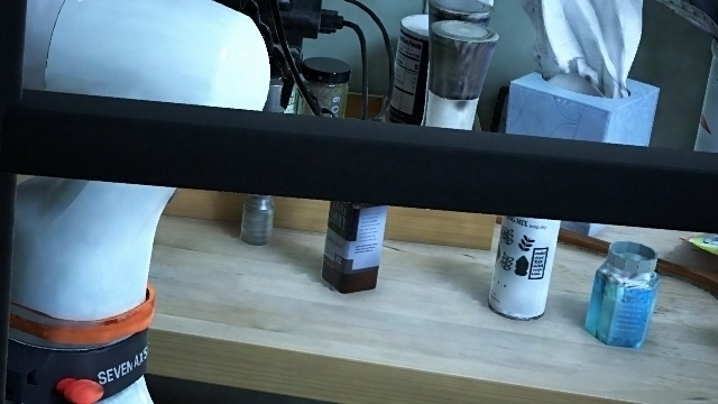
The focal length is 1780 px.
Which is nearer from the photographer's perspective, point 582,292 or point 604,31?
point 582,292

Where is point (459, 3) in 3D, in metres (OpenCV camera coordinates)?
(0.097, -0.191, 1.717)

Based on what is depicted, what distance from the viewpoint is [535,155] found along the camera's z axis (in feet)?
1.86

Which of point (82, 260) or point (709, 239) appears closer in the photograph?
point (82, 260)

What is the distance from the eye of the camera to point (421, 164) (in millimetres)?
562

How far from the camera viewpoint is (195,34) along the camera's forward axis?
3.700 ft

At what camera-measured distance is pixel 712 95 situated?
1.78 m

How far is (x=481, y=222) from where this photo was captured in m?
1.66

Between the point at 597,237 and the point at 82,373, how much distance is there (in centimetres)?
68.0

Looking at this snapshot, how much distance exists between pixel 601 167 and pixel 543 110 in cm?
115.8

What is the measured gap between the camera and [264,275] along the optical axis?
61.46 inches

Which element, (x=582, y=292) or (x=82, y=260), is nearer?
(x=82, y=260)

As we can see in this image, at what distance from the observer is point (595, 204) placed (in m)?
0.57

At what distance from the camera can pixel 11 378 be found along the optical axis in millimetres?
1198

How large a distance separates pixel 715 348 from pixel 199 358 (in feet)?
1.47

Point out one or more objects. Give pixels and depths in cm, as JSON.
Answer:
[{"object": "small blue jar", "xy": [622, 283], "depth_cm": 150.0}, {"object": "dark small bottle", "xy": [358, 237], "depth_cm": 152.7}, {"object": "white salt container", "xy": [522, 297], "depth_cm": 153.4}, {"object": "slim metallic cylinder", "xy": [251, 235], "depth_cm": 161.4}, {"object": "brown wooden spoon", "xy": [708, 278], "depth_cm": 164.9}]

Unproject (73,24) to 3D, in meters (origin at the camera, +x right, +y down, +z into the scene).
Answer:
(-0.182, -0.113, 1.137)

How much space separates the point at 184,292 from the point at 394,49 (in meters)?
0.49
